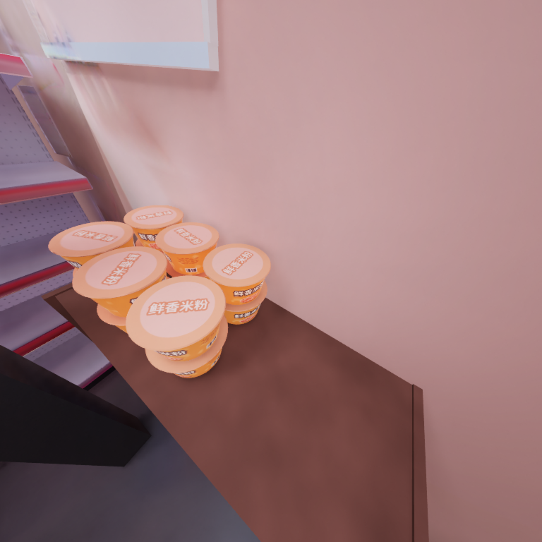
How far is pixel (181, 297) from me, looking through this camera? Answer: Approximately 0.304 m.
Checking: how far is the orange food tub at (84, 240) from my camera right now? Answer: Somewhere near 0.386 m.
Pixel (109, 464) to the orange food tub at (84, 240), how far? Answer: Roughly 1.052 m in a straight line.
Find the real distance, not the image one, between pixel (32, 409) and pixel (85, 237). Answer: About 0.460 m, straight-line.
